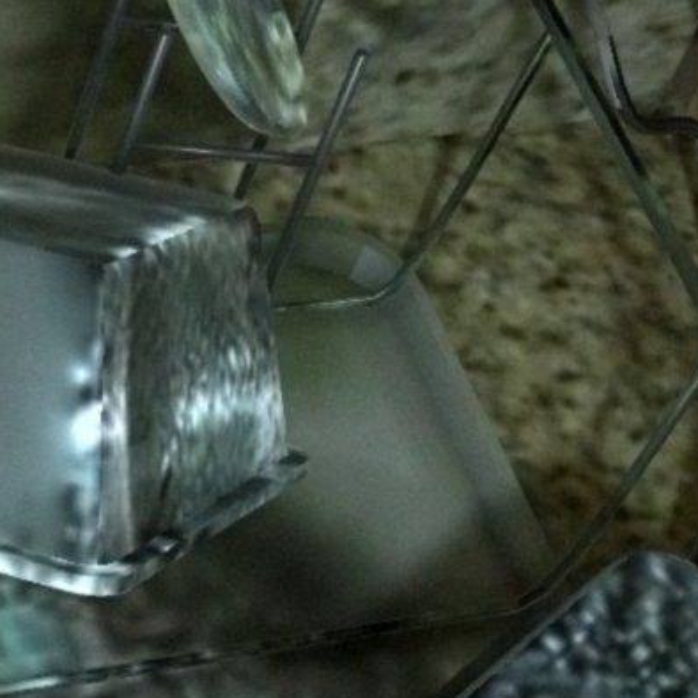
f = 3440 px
What's the z-distance of point <418, 613> from the camera? A rough figure will do. Tell me briefly.
Answer:
From the lens, point <418, 613> is about 96 centimetres away.
Camera-to-translucent oval lid at pixel <238, 31> range? A rough figure will do. Answer in a sentence.
Answer:
The translucent oval lid at pixel <238, 31> has a depth from the camera of 86 centimetres.
In this picture, how far from the camera is point <105, 2>? A rough figure will do. Tell me briefly.
Answer:
From the lens, point <105, 2> is about 98 centimetres away.
